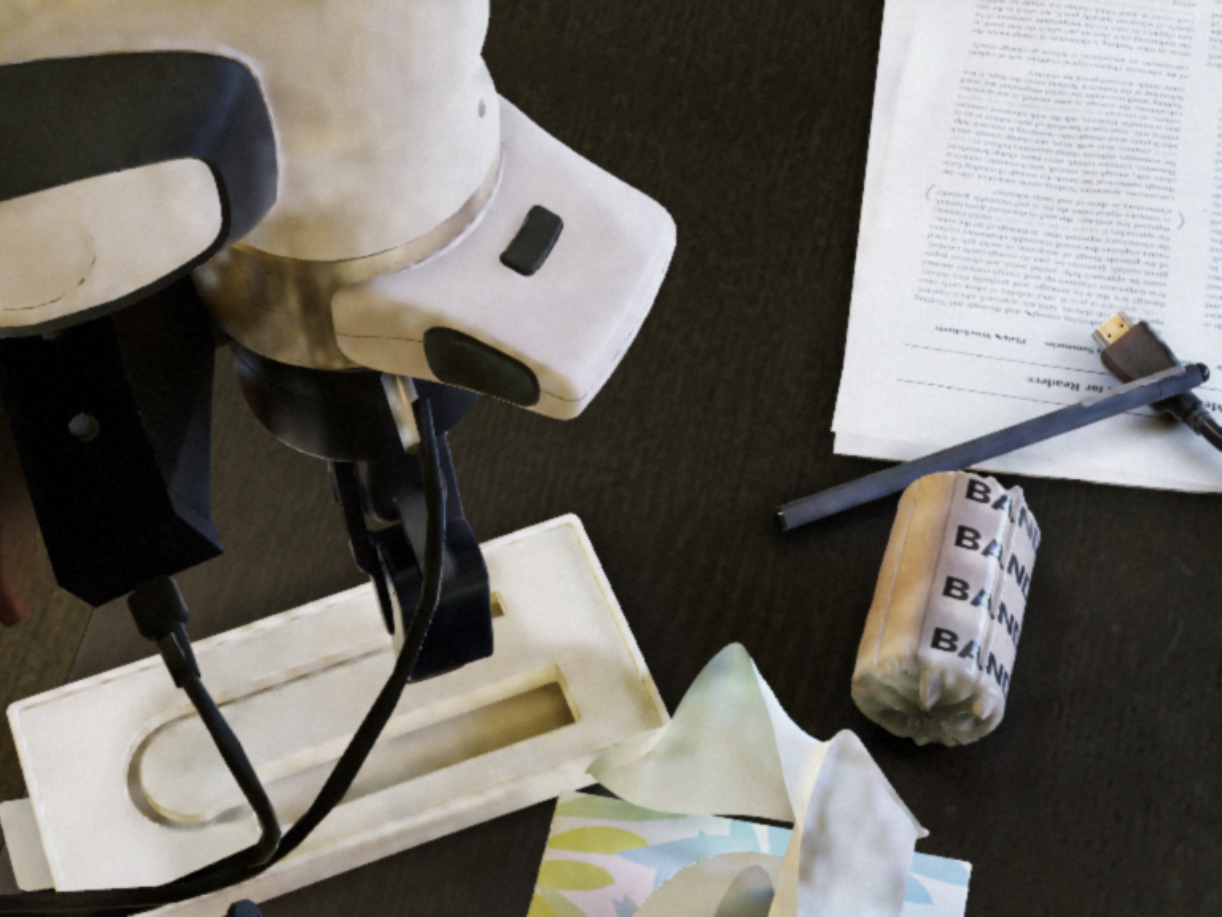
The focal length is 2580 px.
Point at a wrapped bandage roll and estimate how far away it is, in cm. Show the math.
Position in the image: (930, 634)
Endpoints: (917, 744), (974, 474)
Span in the image = sqrt((974 - 917)^2 + (744 - 474)^2) = 276 px
Physical span ≈ 9.0 cm
Depth = focal length * physical span / span in the image = 2580 * 9.0 / 276 = 84.1 cm
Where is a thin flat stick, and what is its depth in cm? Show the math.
Position in the image: (960, 459)
Endpoints: (773, 520), (1209, 368)
Span in the image = sqrt((1209 - 773)^2 + (520 - 368)^2) = 462 px
Physical span ≈ 15.9 cm
Depth = focal length * physical span / span in the image = 2580 * 15.9 / 462 = 88.8 cm
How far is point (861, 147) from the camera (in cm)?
99.0
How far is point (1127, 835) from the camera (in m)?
0.82
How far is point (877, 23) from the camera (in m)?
1.02
